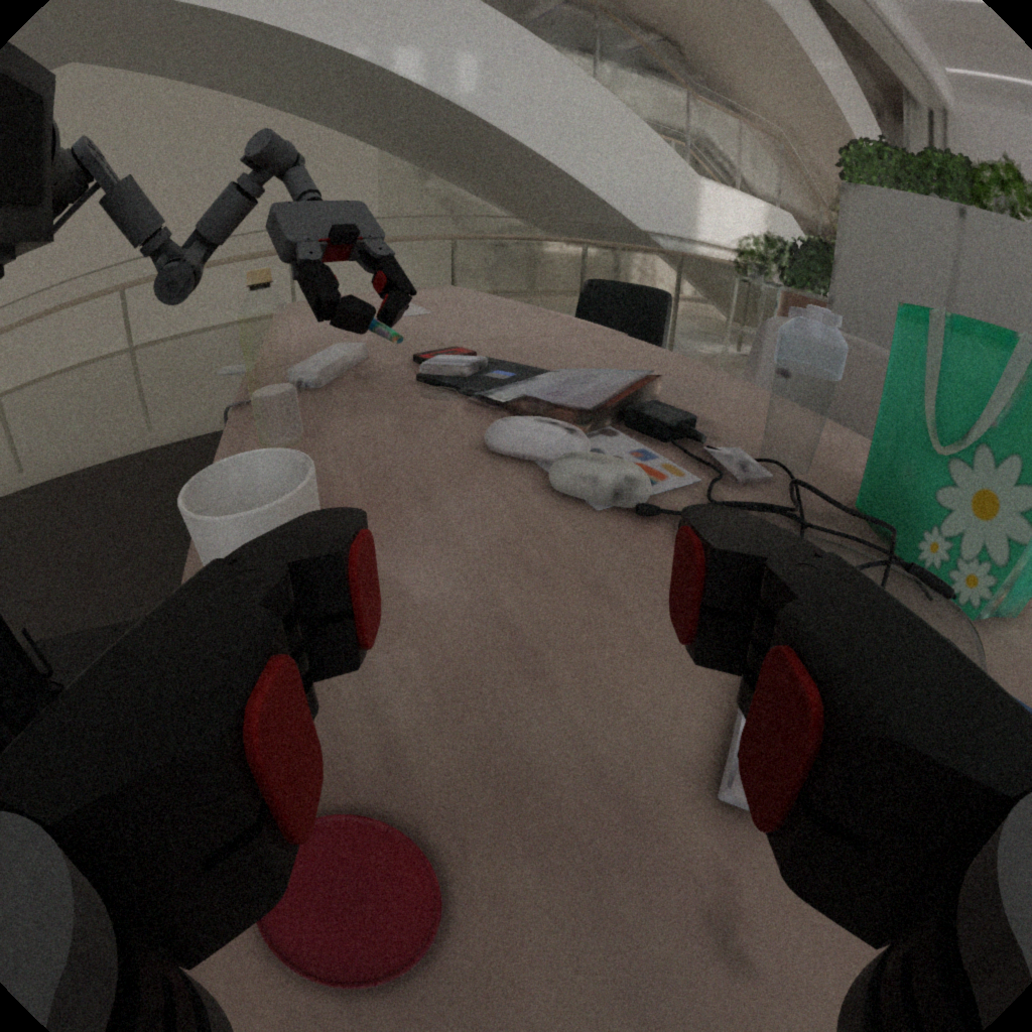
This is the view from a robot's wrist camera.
From the lens, the black power adapter is about 57.9 cm away.
The longest visible dimension of the light grey computer mouse located at [598, 474] is 10.0 cm.
